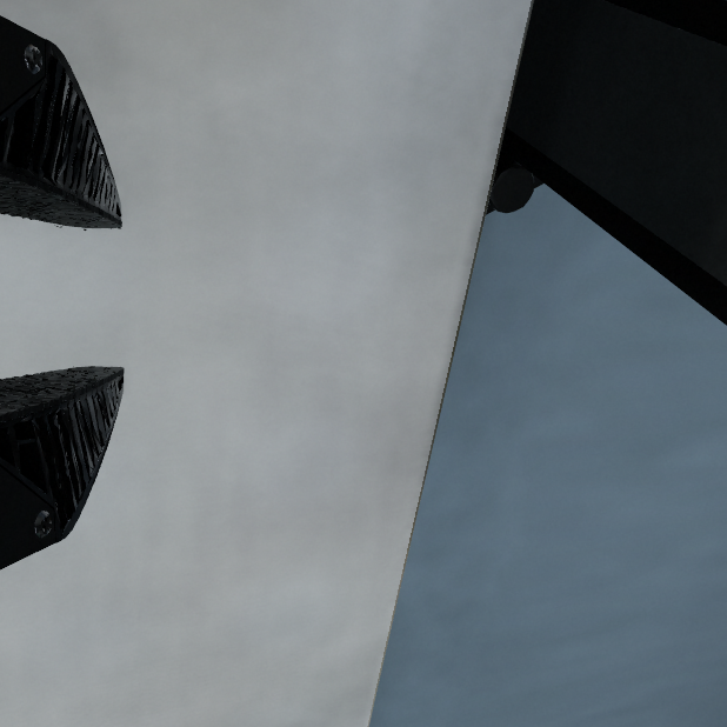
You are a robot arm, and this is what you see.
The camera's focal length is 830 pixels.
closest to cam between point <707, 288> and point <14, 526>? Reply in plain English. Point <14, 526>.
I'd like the distance from the camera to point <568, 20>. Reply in plain English. Depth: 536 millimeters.
Give me the depth of point <61, 131>. Reply in plain English. Point <61, 131> sits about 152 millimeters away.
Let me know the depth of point <73, 141>. Reply in plain English. It's 158 millimeters away.
